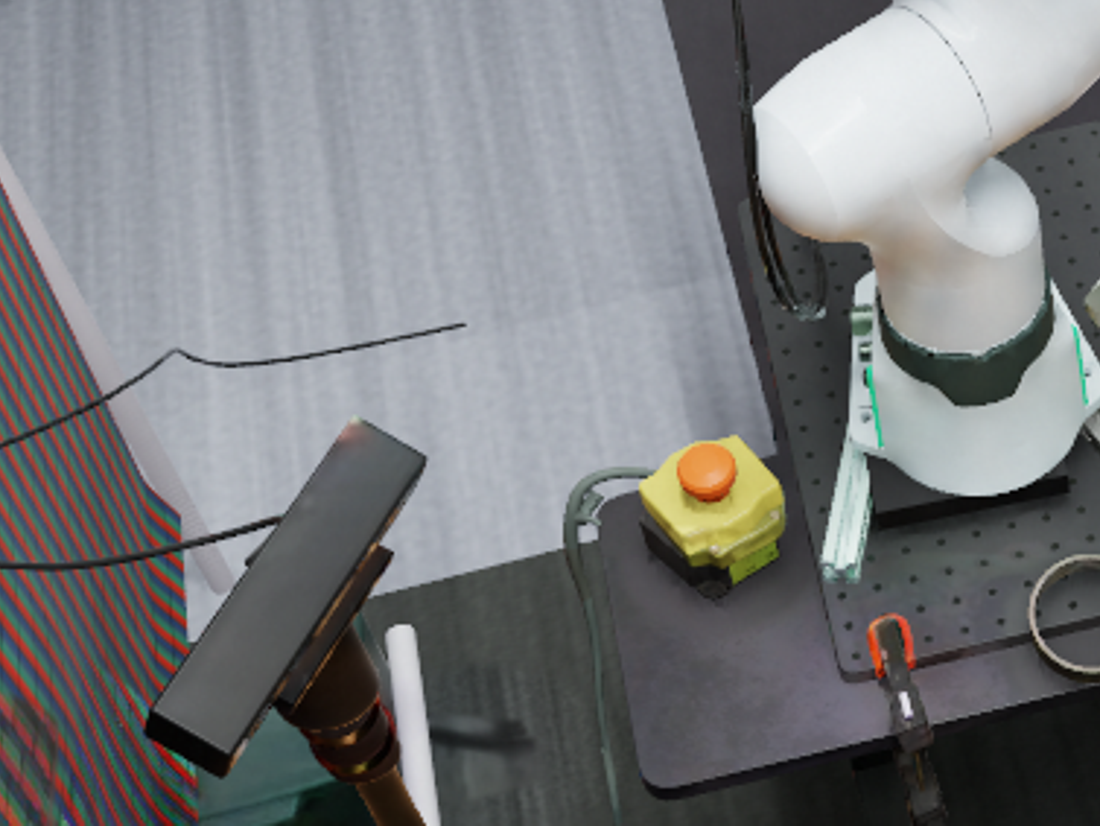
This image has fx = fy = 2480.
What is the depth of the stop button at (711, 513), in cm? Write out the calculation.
Actual size ≈ 10.1 cm
Edges: (672, 455), (753, 574)
Apparent size = √((753 − 672)² + (574 − 455)²) = 144 px
Distance from the camera = focal length × actual size ÷ apparent size = 2480 × 10.1 ÷ 144 = 173.9 cm
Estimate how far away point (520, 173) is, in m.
3.23
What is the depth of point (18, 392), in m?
2.20
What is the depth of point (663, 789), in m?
1.65
